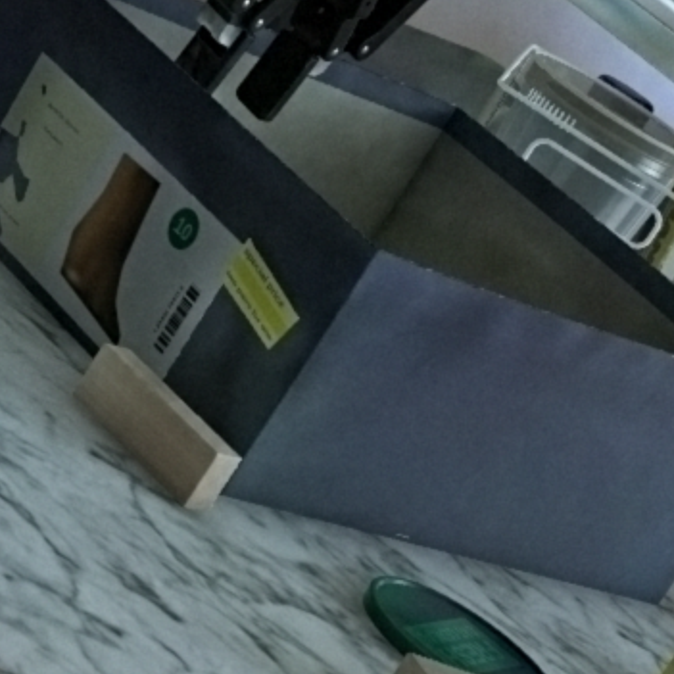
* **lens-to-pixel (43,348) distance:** 116.9 cm
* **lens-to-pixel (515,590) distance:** 125.0 cm
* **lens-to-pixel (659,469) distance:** 129.1 cm
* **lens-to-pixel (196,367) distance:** 115.4 cm
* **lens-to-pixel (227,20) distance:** 124.4 cm
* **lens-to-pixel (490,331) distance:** 116.3 cm
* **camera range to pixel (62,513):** 101.7 cm
